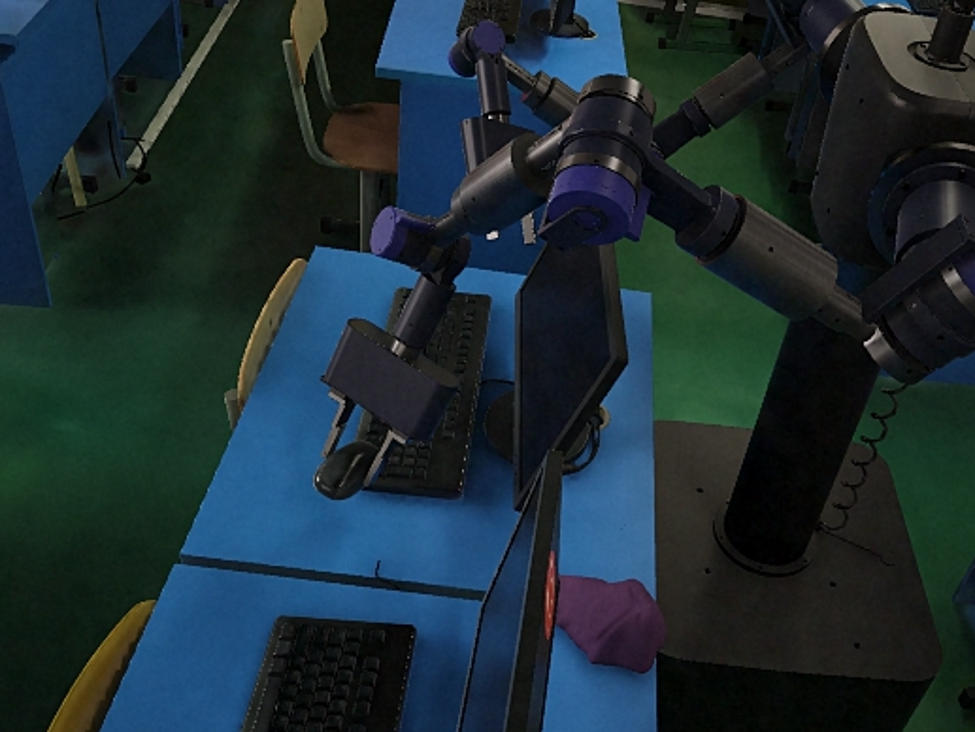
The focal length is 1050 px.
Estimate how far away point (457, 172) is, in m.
2.637
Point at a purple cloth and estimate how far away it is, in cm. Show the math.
Location: (602, 614)
Edge pixels: (608, 665), (614, 583)
Apparent size = √((614 - 608)² + (665 - 583)²) = 82 px
Physical size ≈ 9.7 cm
Depth = focal length × physical size / apparent size = 1050 × 9.7 / 82 = 124.2 cm
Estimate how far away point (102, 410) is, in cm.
251.4
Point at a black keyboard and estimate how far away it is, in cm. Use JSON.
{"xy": [334, 676], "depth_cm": 118.4}
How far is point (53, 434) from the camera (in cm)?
243.2
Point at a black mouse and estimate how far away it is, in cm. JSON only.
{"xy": [349, 465], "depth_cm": 133.0}
